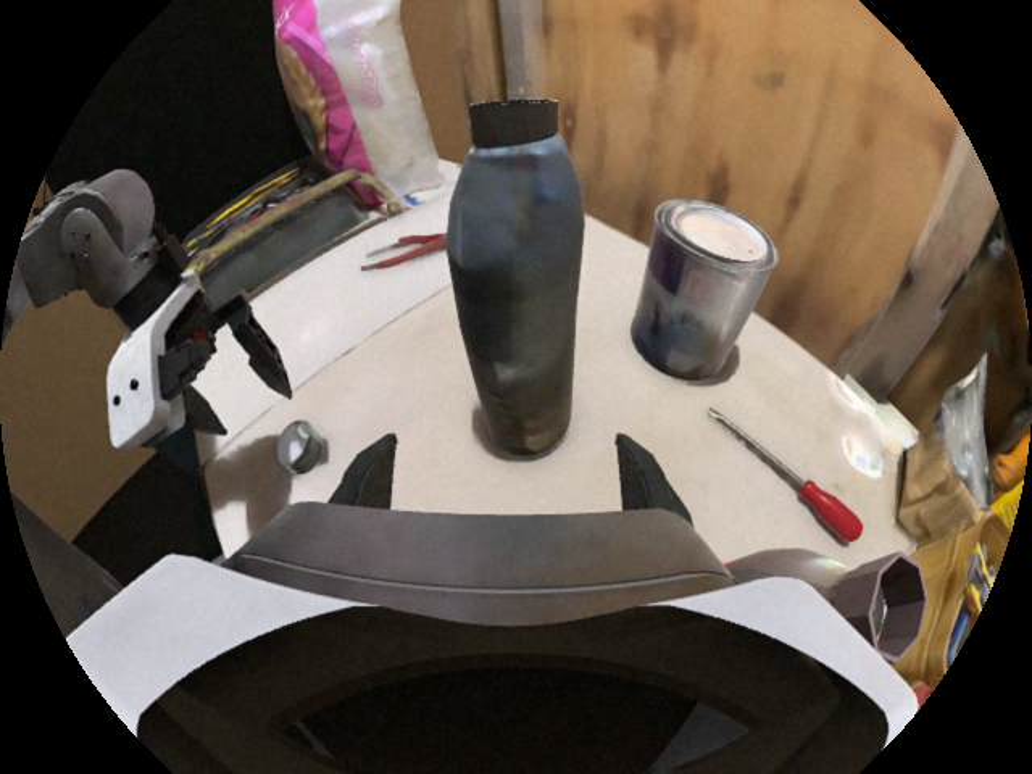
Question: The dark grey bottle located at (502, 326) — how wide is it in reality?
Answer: 6.5 centimeters

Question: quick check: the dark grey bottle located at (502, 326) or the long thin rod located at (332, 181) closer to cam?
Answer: The dark grey bottle

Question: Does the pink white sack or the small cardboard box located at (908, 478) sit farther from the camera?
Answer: The pink white sack

